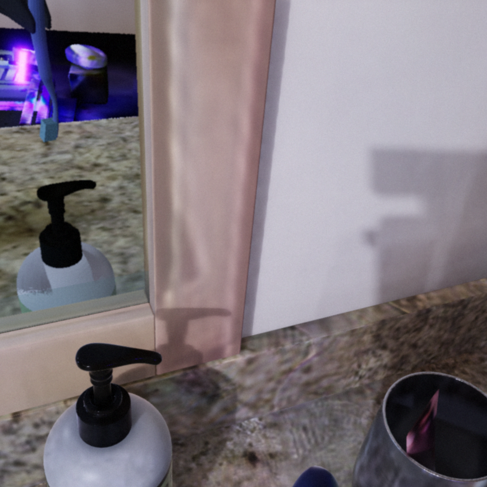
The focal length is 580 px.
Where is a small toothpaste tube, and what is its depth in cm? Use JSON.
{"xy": [424, 423], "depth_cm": 33.4}
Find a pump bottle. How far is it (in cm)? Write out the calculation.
Pixel: (107, 452)
Edge pixels: (59, 416), (162, 416)
Size in the image = 162 − 59 = 103 px
Physical size ≈ 5.4 cm
Distance from the camera = focal length × physical size / size in the image = 580 × 5.4 / 103 = 30.4 cm
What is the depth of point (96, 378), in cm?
27.6
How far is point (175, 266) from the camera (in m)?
0.343
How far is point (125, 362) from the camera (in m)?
0.272
